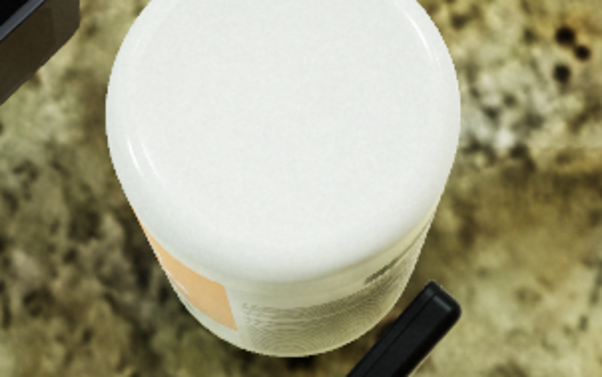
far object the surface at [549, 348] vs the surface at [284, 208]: The surface at [549, 348]
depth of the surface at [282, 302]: 8.1in
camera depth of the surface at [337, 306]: 8.6in
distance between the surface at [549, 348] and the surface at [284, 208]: 4.6in
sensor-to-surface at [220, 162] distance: 7.7in
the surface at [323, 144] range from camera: 7.7in
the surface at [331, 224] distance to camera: 7.5in
